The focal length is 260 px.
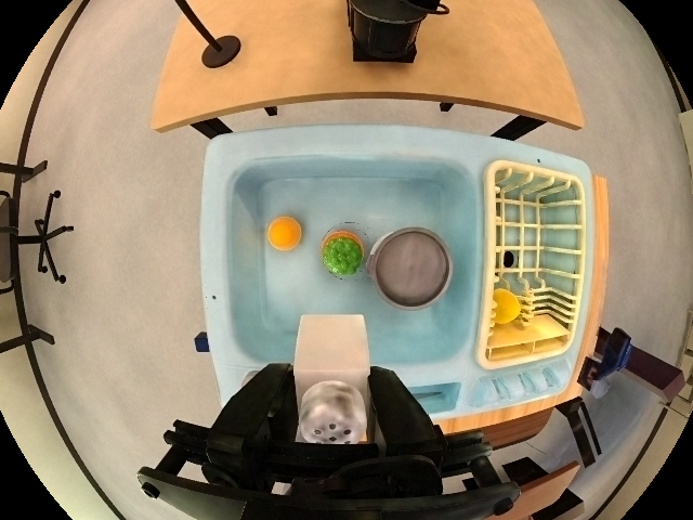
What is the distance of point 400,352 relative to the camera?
22.3 cm

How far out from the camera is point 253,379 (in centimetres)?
8.1

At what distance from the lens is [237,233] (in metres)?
0.210

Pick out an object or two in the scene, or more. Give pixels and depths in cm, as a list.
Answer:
- yellow dish rack (509, 349): 21.3 cm
- blue clamp (615, 342): 23.4 cm
- white container (343, 349): 10.5 cm
- orange yellow toy food (279, 234): 21.2 cm

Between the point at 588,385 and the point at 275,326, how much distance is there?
0.536 metres

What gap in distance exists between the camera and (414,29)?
22.2cm

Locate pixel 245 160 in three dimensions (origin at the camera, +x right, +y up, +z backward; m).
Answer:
(-0.083, 0.081, -0.191)

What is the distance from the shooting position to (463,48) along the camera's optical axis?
11.72 inches

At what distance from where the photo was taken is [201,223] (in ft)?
0.638

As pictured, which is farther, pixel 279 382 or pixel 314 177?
pixel 314 177

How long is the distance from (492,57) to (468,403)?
0.505 meters

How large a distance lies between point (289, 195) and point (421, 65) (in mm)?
290

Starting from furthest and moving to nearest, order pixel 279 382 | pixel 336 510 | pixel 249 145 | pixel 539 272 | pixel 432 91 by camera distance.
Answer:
pixel 432 91 > pixel 539 272 > pixel 249 145 > pixel 279 382 > pixel 336 510

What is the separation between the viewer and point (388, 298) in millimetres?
195

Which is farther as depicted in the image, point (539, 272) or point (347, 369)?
point (539, 272)

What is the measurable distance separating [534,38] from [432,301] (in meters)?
0.583

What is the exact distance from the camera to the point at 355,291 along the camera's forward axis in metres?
0.253

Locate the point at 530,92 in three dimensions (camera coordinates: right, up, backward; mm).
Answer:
(315, 287, -302)
